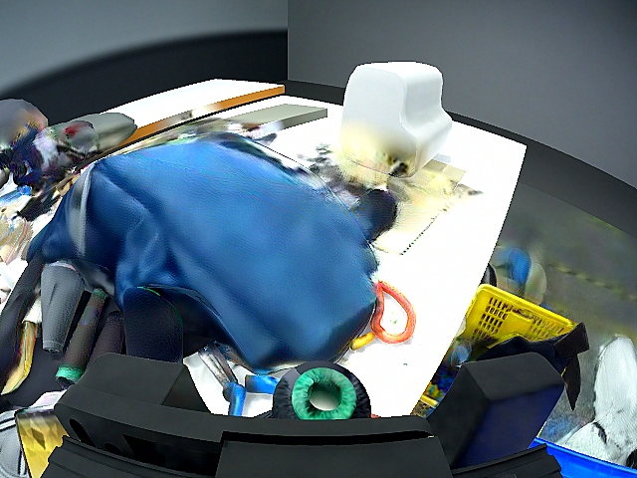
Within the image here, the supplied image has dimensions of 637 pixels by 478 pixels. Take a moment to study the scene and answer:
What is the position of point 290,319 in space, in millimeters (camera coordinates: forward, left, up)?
(268, 25, -71)

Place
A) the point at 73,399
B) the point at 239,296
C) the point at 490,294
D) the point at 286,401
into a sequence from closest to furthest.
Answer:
the point at 73,399
the point at 286,401
the point at 239,296
the point at 490,294

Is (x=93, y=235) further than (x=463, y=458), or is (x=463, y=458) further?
(x=93, y=235)

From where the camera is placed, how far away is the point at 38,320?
10.41 inches

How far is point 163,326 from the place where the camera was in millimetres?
244

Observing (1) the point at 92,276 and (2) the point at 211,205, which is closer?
(2) the point at 211,205

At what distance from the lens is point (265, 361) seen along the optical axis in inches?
10.18

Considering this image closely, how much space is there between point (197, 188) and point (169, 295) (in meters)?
0.108

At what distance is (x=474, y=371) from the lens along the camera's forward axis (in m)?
0.046

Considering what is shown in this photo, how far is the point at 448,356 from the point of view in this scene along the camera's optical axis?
1.079m

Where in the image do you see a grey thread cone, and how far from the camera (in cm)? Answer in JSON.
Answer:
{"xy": [59, 287], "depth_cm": 27.7}

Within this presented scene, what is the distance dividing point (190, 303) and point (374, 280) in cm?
19.5

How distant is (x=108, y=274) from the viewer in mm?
306

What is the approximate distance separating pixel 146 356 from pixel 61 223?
0.804ft

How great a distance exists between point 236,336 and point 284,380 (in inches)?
5.98

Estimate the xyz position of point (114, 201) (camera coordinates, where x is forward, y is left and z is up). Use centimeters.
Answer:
(29.2, 22.4, 4.1)

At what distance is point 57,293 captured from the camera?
0.272 metres

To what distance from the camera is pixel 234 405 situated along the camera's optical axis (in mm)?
230

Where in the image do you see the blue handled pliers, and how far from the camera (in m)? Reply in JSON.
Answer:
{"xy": [268, 386], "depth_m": 0.247}
